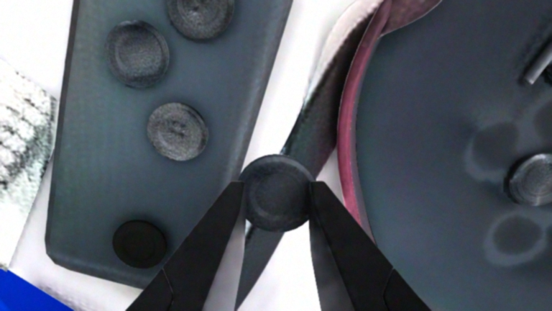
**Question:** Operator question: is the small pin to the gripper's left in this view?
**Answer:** no

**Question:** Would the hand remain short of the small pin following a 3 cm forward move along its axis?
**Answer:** yes

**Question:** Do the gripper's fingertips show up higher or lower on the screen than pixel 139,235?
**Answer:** Higher.

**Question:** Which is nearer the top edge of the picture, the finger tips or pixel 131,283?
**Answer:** The finger tips.

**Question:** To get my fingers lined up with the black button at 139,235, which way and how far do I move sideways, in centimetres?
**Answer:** 6.2 cm left.

